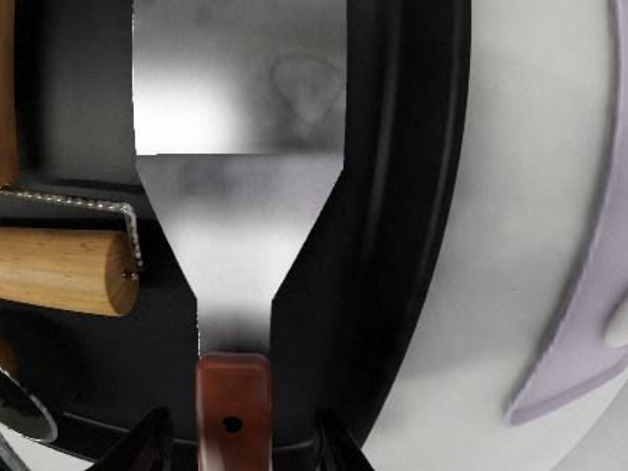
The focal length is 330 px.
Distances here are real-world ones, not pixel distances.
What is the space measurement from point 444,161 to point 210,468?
0.11 m

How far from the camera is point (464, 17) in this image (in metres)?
0.07

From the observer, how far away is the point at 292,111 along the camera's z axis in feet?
0.32

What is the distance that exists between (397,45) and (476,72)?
0.115 feet

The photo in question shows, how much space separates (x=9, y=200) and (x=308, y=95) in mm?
127

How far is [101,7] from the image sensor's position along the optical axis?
0.07 metres

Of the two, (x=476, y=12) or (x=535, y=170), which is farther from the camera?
(x=535, y=170)

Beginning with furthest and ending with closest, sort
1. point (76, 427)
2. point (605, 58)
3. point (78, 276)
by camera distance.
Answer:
point (76, 427), point (605, 58), point (78, 276)

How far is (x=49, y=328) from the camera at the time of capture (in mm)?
118

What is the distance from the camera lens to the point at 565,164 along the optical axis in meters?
0.12

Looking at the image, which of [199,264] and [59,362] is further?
[59,362]

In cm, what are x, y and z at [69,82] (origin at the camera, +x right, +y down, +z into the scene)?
(-8.3, -5.1, 8.1)

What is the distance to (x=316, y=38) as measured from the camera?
8.8 cm

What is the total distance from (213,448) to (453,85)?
0.12m

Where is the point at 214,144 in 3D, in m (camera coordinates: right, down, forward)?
(-0.031, -0.028, 0.097)

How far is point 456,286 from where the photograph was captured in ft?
0.45

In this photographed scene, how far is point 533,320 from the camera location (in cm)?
16.0
